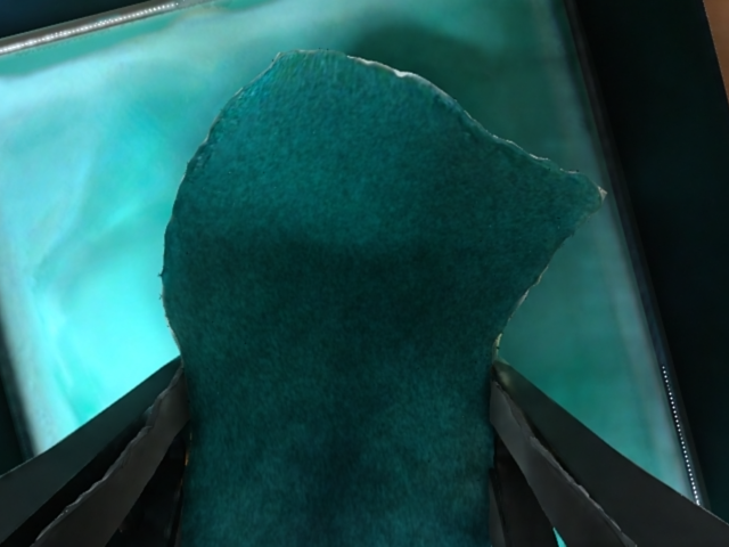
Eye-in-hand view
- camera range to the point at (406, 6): 0.135 m
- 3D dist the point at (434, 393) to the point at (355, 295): 0.021 m
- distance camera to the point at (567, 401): 0.137 m
